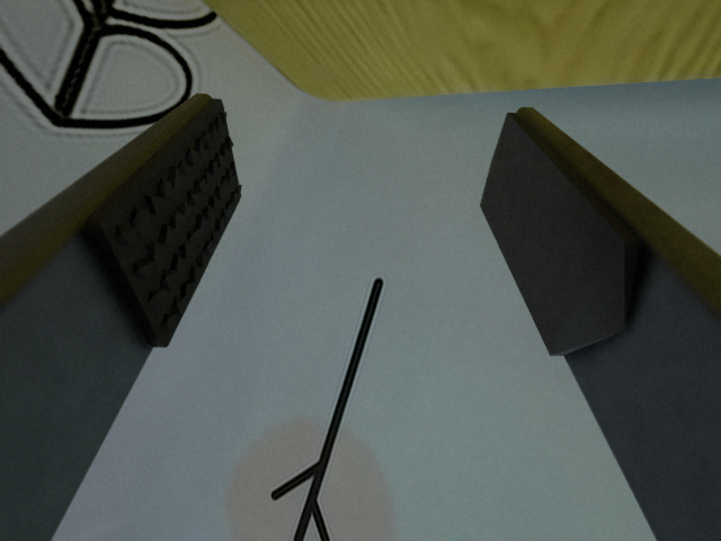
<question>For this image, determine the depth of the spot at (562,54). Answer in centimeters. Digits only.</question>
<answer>15.1</answer>
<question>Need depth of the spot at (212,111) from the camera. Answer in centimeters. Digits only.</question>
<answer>7.5</answer>
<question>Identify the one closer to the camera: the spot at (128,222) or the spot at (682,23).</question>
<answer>spot at (128,222)</answer>
